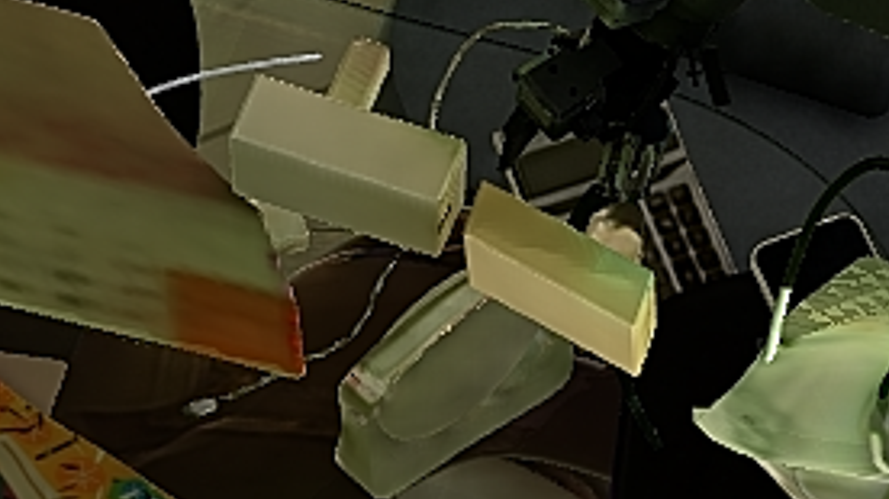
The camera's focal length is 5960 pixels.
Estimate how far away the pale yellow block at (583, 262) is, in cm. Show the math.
Actual span ≈ 10.9 cm
Edges: (473, 202), (653, 301)
Span in the image = √((653 - 473)² + (301 - 202)²) = 205 px
Distance = focal length · actual span / span in the image = 5960 · 10.9 / 205 = 316.9 cm
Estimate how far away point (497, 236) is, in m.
3.148
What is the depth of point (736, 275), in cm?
406.2
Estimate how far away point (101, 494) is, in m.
4.006
